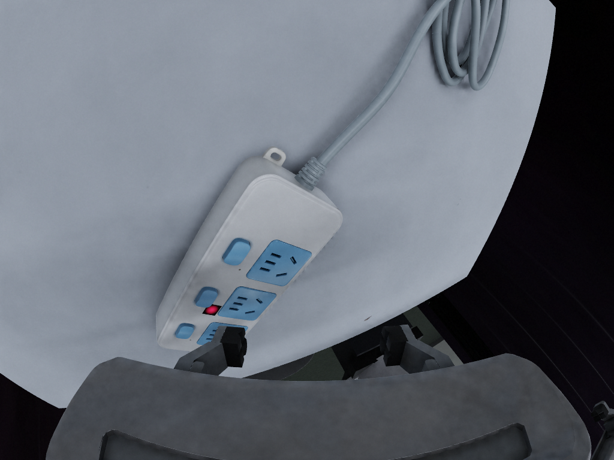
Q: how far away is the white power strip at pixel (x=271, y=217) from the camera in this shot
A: 144 mm
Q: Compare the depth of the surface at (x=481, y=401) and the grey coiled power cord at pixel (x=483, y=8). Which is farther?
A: the grey coiled power cord at pixel (x=483, y=8)
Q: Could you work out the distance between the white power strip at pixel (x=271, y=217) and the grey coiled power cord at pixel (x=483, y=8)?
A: 223 mm
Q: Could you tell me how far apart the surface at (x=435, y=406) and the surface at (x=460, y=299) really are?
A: 1752 mm
